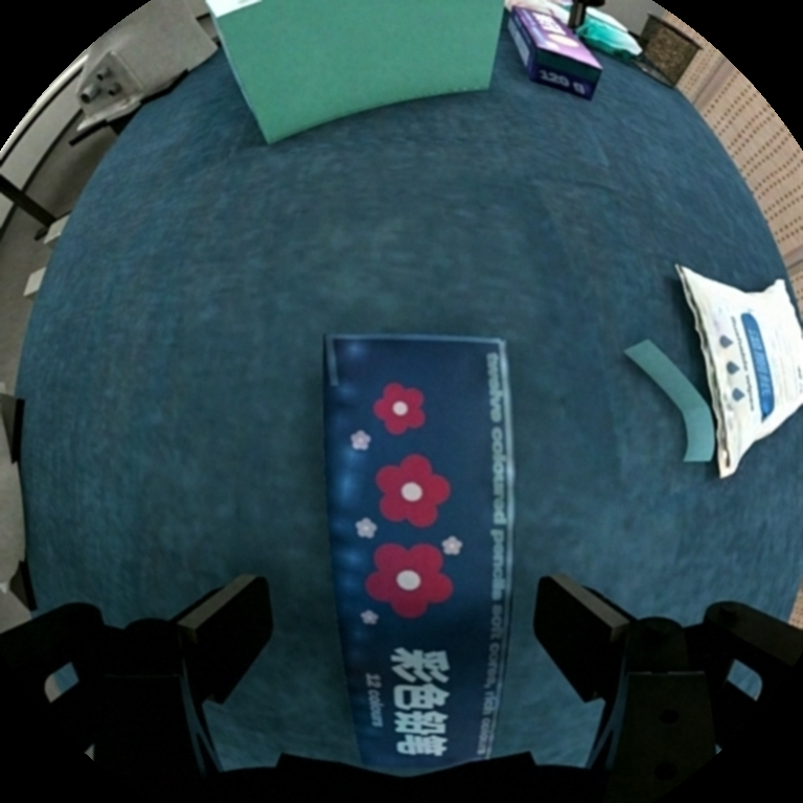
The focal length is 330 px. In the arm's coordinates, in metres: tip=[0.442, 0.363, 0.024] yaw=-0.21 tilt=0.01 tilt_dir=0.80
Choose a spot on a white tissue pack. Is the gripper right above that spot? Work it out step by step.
White tissue pack: pixel (746, 347)
Spot straight below the gripper: (402, 573)
Gap right in the image ≈ 0.192 m
Gap up in the image ≈ 0.093 m
Image right, in the arm's axes = (cos(yaw), sin(yaw)) = (cos(-0.21), sin(-0.21)) = (0.978, -0.208)
Image up, in the arm's axes = (-sin(yaw), cos(yaw)) = (0.208, 0.978)
Move = gap right × image right + gap up × image up = 0.192 × (0.978, -0.208) + 0.093 × (0.208, 0.978) = (0.207, 0.051) m
Goal = tip + move = (0.442, 0.363) + (0.207, 0.051) = (0.649, 0.414) m
Length of the move = √(0.207² + 0.051²) = 0.213 m
Lined up (within 0.02 m)? 0.213 ≥ 0.02, so no
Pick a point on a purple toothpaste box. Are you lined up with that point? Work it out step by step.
Purple toothpaste box: pixel (560, 74)
Spot straight below the gripper: (402, 573)
Gap right in the image ≈ 0.129 m
Gap up in the image ≈ 0.329 m
Image right, in the arm's axes = (cos(yaw), sin(yaw)) = (cos(-0.21), sin(-0.21)) = (0.978, -0.208)
Image up, in the arm's axes = (-sin(yaw), cos(yaw)) = (0.208, 0.978)
Move = gap right × image right + gap up × image up = 0.129 × (0.978, -0.208) + 0.329 × (0.208, 0.978) = (0.195, 0.295) m
Goal = tip + move = (0.442, 0.363) + (0.195, 0.295) = (0.637, 0.658) m
Length of the move = √(0.195² + 0.295²) = 0.354 m
Lined up (within 0.02 m)? 0.354 ≥ 0.02, so no
